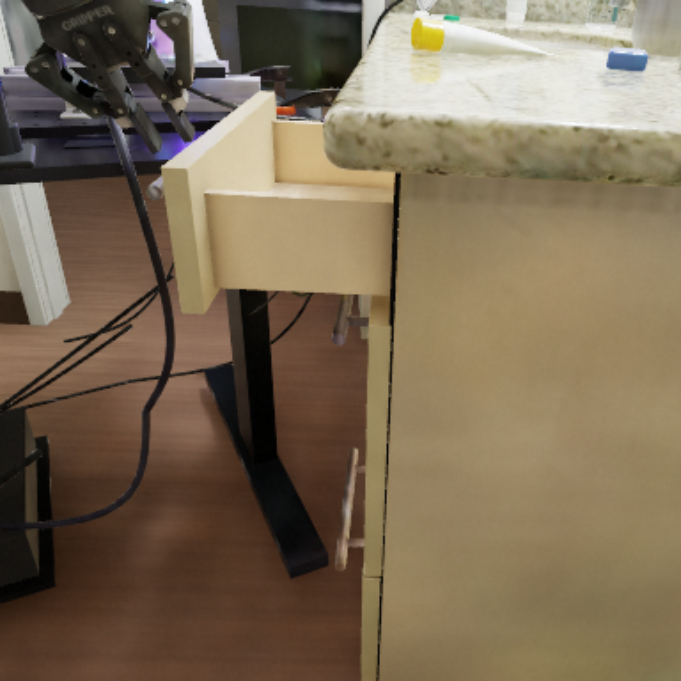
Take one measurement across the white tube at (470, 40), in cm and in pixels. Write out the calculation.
True size ≈ 14.1 cm
Endpoints: (411, 33), (536, 48)
Size in pixels = √((536 − 411)² + (48 − 33)²) = 126 px
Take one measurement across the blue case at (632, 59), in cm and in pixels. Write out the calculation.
True size ≈ 3.8 cm
Endpoints: (608, 57), (647, 61)
Size in pixels = √((647 − 608)² + (61 − 57)²) = 39 px
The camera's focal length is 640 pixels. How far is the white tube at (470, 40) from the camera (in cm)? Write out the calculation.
Depth = focal length × true size ÷ size in pixels = 640 × 14.1 ÷ 126 = 71.6 cm
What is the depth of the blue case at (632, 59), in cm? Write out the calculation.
Depth = focal length × true size ÷ size in pixels = 640 × 3.8 ÷ 39 = 62.4 cm
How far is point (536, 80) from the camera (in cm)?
54.7
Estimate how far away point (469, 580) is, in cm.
62.7
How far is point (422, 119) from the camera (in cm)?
38.4
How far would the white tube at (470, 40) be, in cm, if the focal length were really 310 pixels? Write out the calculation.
Depth = focal length × true size ÷ size in pixels = 310 × 14.1 ÷ 126 = 34.7 cm
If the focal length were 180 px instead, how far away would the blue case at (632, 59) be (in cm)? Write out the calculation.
Depth = focal length × true size ÷ size in pixels = 180 × 3.8 ÷ 39 = 17.5 cm
